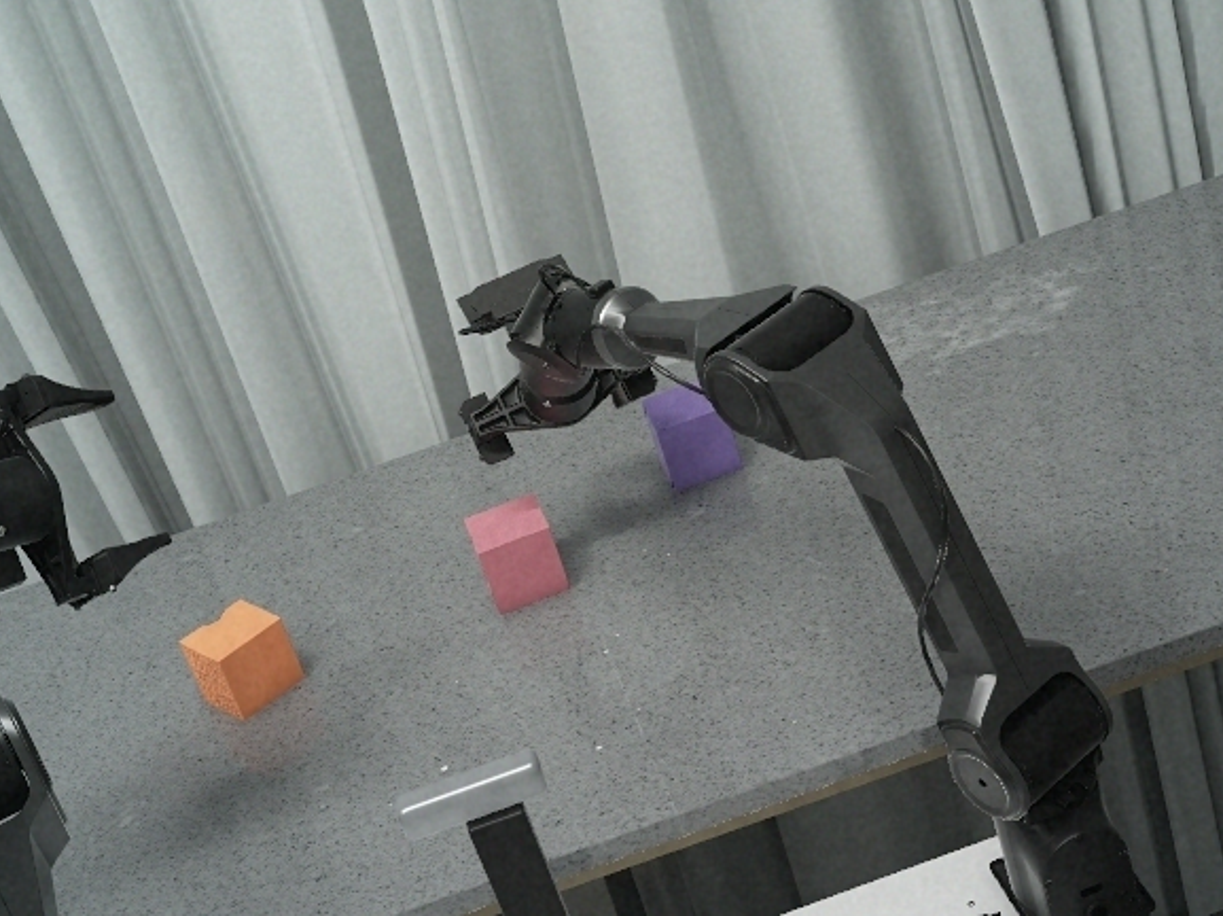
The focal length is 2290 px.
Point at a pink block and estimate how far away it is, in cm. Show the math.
Location: (516, 571)
Endpoints: (500, 506), (536, 601)
Apparent size = √((536 - 500)² + (601 - 506)²) = 102 px
Real size ≈ 8.3 cm
Depth = focal length × real size / apparent size = 2290 × 8.3 / 102 = 186.3 cm
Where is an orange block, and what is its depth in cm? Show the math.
Location: (229, 654)
Endpoints: (216, 621), (272, 701)
Apparent size = √((272 - 216)² + (701 - 621)²) = 98 px
Real size ≈ 7.7 cm
Depth = focal length × real size / apparent size = 2290 × 7.7 / 98 = 179.9 cm
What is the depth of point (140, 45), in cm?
190.6
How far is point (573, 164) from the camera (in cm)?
204.9
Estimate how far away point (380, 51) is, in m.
1.947
